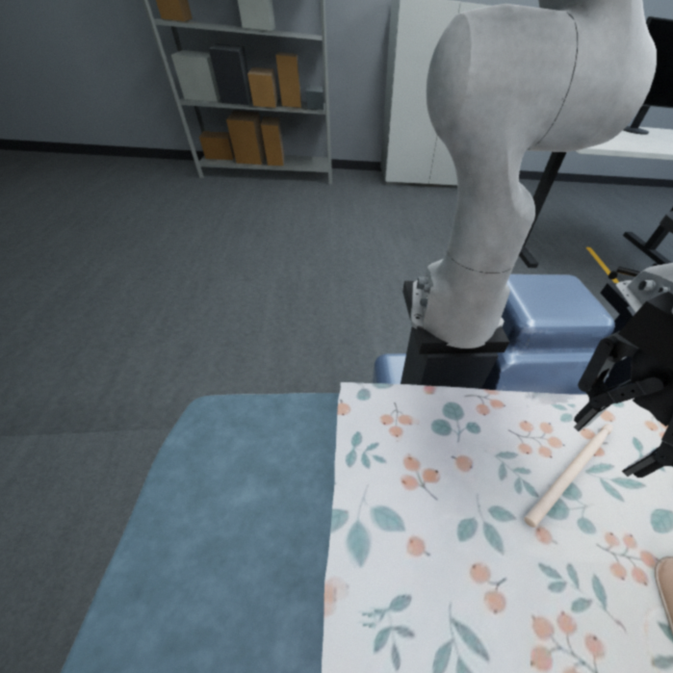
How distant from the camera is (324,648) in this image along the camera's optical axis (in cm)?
24.8

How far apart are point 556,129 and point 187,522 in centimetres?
61.9

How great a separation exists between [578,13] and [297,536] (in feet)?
2.02

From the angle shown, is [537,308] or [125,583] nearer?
[125,583]

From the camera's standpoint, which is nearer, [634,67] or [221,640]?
[221,640]

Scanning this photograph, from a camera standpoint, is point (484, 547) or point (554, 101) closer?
point (484, 547)

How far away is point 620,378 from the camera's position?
0.63 metres

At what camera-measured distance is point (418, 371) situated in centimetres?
62.6

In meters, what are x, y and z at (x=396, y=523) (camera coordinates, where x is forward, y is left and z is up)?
(0.333, -0.077, -0.240)

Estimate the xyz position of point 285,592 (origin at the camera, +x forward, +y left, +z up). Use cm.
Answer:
(28.9, 5.3, -28.2)

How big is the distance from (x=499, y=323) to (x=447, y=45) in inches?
15.84

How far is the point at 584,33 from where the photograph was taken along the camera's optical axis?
33.4 centimetres

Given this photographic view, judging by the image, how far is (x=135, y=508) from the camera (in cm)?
37.5

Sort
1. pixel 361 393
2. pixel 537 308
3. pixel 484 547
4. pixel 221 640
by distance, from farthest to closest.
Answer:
pixel 537 308
pixel 361 393
pixel 484 547
pixel 221 640

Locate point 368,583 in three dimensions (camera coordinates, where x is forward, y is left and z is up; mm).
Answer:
(286, -36, -280)

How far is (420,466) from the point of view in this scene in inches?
15.33

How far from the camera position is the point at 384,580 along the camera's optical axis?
0.29 metres

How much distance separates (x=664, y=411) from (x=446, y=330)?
1.147 feet

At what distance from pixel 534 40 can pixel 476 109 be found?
2.63 inches

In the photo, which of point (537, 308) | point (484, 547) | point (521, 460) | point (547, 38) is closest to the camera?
point (484, 547)

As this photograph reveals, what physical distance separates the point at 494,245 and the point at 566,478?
34.0 cm

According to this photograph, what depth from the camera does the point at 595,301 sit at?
2.067 ft

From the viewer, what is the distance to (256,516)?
1.165 feet
